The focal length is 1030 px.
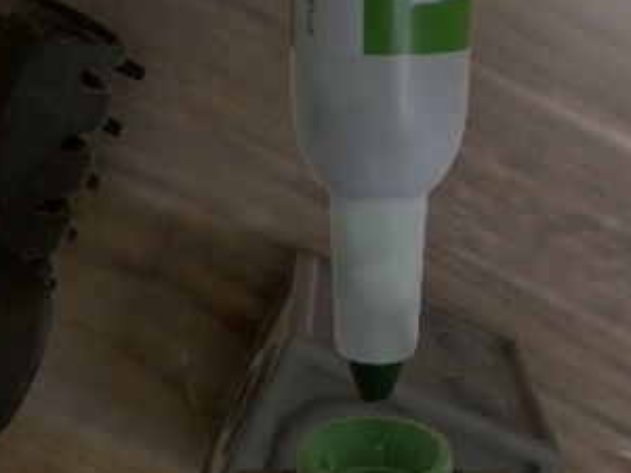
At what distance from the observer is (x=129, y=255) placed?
0.226m

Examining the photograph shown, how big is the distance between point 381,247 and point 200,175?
132 mm

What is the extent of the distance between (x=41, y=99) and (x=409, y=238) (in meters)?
0.107

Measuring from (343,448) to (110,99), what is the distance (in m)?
0.106

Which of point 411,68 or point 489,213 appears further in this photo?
point 489,213

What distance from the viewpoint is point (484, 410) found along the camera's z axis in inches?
7.33

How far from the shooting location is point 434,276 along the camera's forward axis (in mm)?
226

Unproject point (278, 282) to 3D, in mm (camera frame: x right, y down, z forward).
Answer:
(-8, 10, 227)

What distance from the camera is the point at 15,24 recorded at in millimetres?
182

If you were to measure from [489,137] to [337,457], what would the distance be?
120 millimetres

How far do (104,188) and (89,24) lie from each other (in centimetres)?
3.5

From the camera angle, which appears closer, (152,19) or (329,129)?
(329,129)

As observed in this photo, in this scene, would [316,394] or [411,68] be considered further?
[316,394]

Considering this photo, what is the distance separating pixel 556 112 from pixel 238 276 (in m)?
0.077

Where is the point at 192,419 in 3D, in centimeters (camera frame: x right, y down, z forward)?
(-2.8, 4.2, 23.7)

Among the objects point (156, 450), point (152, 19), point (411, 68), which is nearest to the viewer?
point (411, 68)

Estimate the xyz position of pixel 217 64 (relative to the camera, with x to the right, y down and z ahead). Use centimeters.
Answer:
(-2.0, -3.6, 21.4)

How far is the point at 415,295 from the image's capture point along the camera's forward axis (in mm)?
97

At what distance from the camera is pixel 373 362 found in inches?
3.83

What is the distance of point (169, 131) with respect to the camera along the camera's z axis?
0.716ft

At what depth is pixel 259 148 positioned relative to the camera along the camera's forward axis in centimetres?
21.9

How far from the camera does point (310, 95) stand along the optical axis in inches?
3.50

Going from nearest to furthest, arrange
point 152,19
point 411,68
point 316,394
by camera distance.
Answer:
point 411,68
point 316,394
point 152,19
